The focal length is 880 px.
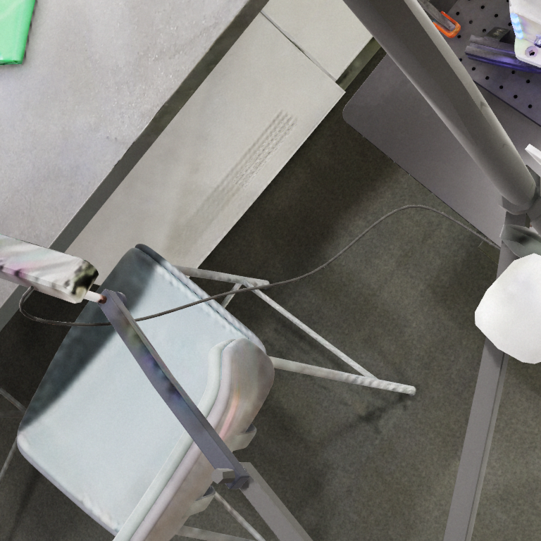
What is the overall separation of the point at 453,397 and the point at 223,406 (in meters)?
0.905

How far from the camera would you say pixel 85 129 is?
1394mm

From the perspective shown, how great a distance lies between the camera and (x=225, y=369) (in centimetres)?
128.3

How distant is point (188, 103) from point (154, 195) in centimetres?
25.3

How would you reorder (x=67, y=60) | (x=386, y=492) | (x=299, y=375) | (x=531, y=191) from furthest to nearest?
(x=299, y=375)
(x=386, y=492)
(x=67, y=60)
(x=531, y=191)

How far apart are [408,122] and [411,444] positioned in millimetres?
1008

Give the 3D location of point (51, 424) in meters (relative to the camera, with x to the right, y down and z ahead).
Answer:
(-0.437, 0.307, 1.759)

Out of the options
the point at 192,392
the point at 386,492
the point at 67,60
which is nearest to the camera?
the point at 67,60

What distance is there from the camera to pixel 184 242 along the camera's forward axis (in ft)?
7.450

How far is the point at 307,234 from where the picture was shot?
228.4 cm

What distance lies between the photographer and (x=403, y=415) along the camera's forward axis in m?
2.075

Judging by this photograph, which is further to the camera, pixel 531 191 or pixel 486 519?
pixel 486 519

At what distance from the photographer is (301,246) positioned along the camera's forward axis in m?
2.285

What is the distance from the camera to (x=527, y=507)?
75.19 inches

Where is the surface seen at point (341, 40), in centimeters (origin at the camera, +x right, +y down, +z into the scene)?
(17.2, -55.4, 212.4)

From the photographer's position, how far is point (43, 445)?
173.1cm

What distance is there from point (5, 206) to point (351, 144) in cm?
107.4

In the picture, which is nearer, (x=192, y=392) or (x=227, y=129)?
(x=192, y=392)

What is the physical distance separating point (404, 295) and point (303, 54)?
62.1 centimetres

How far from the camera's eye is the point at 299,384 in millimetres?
2214

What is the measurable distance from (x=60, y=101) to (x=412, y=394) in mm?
1084

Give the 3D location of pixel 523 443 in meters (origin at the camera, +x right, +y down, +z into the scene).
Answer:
(0.557, 0.380, 1.939)

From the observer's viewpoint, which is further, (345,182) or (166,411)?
(345,182)
